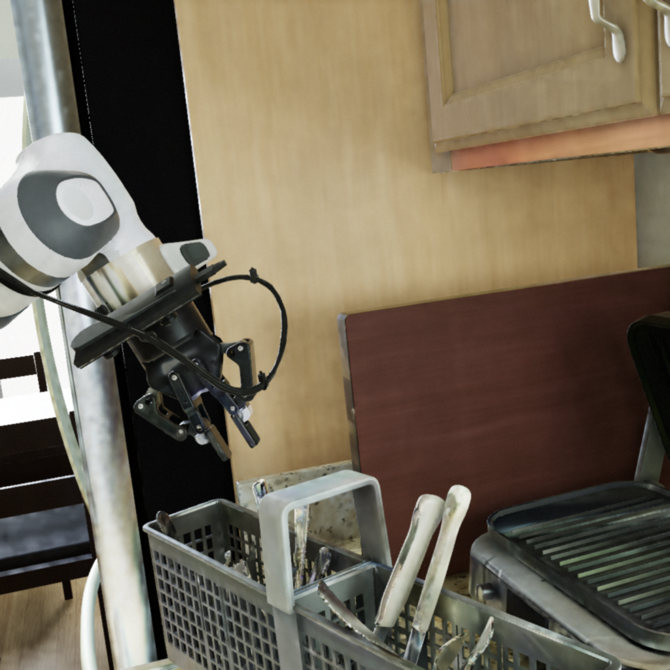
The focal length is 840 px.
direct distance the silver utensil at 453,650–the spot at pixel 286,94 = 703 mm
the silver utensil at 453,650/the knife at 434,510 closer to camera = The silver utensil
viewer distance to the metal utensil at 479,645 = 610 mm
the spot at pixel 580,660 vs the spot at pixel 16,466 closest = The spot at pixel 580,660
distance between the metal utensil at 479,645 and the knife at 434,510 = 103 mm
camera depth of the spot at pixel 610,241 = 1174 mm
depth to the spot at pixel 197,631 = 793 mm
